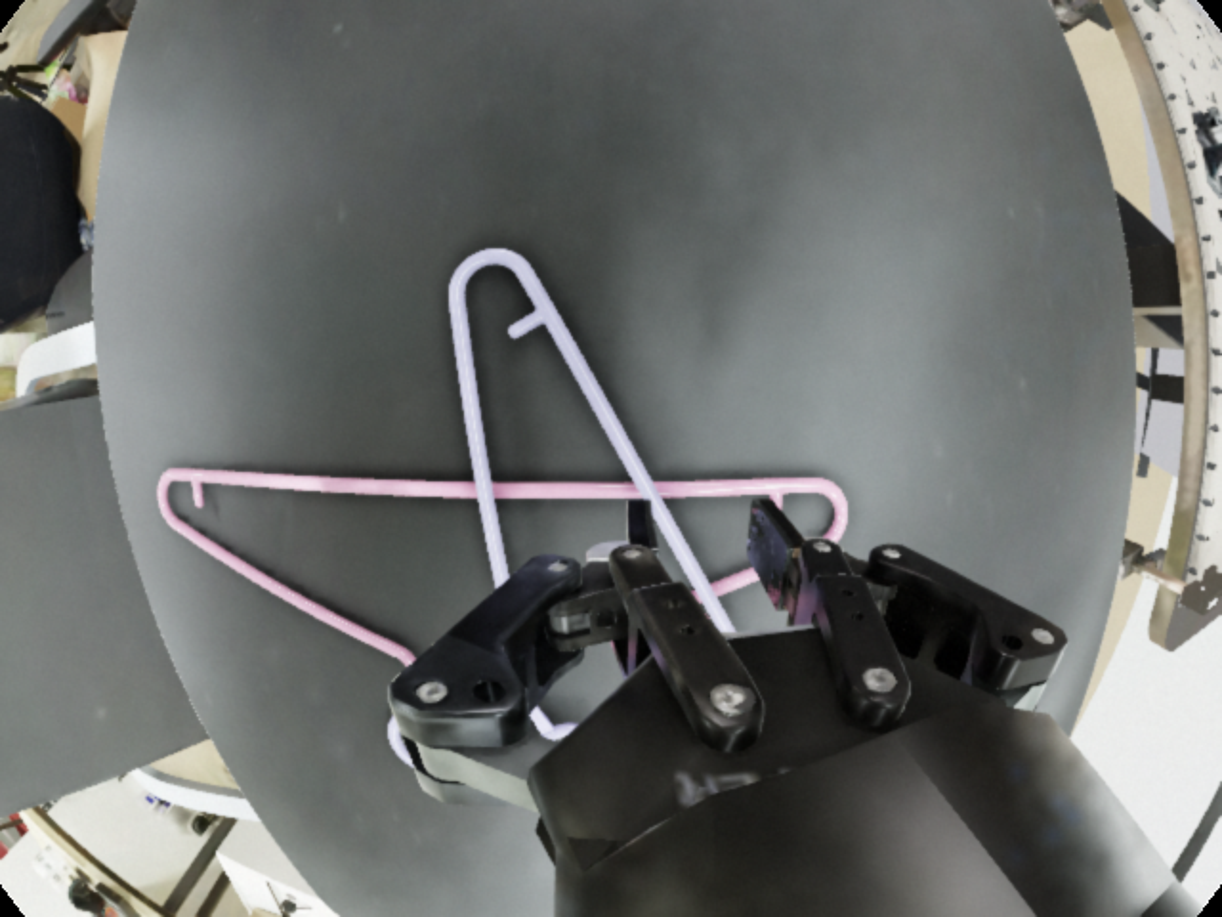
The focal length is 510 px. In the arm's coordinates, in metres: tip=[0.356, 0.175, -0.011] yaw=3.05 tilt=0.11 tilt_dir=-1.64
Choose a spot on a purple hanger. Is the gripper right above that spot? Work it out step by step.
Purple hanger: pixel (457, 281)
Spot straight below the gripper: (678, 491)
Error right in the image ≈ -0.093 m
Error up in the image ≈ 0.091 m
Image right, in the arm's axes = (cos(yaw), sin(yaw)) = (cos(3.05), sin(3.05)) = (-0.996, 0.091)
Image up, in the arm's axes = (-sin(yaw), cos(yaw)) = (-0.091, -0.996)
Move = error right * image right + error up * image up = -0.093 * (-0.996, 0.091) + 0.091 * (-0.091, -0.996) = (0.084, -0.099) m
Target = tip + move = (0.356, 0.175) + (0.084, -0.099) = (0.440, 0.076) m
Distance to move = sqrt(0.084^2 + (-0.099)^2) = 0.130 m
Lined up (within 0.02 m)? 0.130 >= 0.02, so no
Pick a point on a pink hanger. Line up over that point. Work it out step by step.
Pink hanger: pixel (421, 486)
Spot straight below the gripper: (678, 491)
Error right in the image ≈ -0.116 m
Error up in the image ≈ 0.002 m
Image right, in the arm's axes = (cos(yaw), sin(yaw)) = (cos(3.05), sin(3.05)) = (-0.996, 0.091)
Image up, in the arm's axes = (-sin(yaw), cos(yaw)) = (-0.091, -0.996)
Move = error right * image right + error up * image up = -0.116 * (-0.996, 0.091) + 0.002 * (-0.091, -0.996) = (0.115, -0.013) m
Target = tip + move = (0.356, 0.175) + (0.115, -0.013) = (0.471, 0.162) m
Distance to move = sqrt(0.115^2 + (-0.013)^2) = 0.116 m
Lined up before moving (within 0.02 m)? 0.116 >= 0.02, so no
